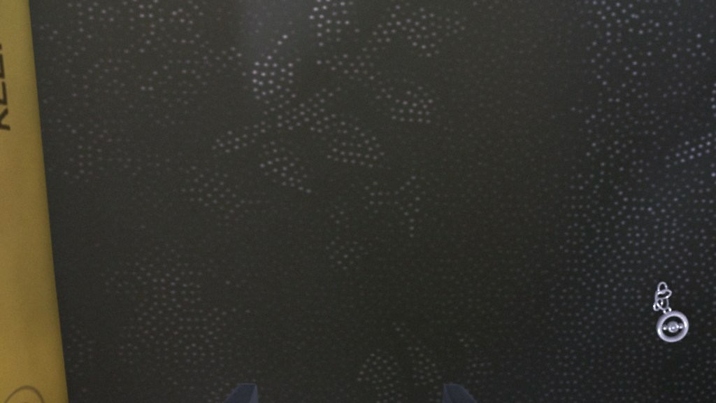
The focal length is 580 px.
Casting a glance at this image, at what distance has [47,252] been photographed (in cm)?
21.1

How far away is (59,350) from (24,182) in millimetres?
66

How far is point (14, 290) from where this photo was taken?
0.611 ft

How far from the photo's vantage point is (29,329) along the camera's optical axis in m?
0.20

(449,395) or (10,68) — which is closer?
(449,395)

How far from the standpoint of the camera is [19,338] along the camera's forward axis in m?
0.19

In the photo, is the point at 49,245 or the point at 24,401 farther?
the point at 49,245

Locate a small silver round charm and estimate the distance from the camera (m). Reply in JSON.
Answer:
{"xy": [673, 329], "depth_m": 0.226}

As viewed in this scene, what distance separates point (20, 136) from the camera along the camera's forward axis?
0.19m

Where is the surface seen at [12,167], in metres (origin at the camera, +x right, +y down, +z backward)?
(-0.111, -0.011, -0.187)

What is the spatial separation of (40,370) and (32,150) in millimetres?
76

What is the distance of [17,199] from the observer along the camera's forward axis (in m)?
0.19

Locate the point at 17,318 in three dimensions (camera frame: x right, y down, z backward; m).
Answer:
(-0.110, 0.038, -0.188)

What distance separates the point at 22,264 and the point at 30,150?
0.127 ft

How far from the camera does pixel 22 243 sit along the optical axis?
0.629ft

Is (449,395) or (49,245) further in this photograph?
(49,245)

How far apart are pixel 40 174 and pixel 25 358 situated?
0.06 metres

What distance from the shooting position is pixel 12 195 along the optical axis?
0.611 ft
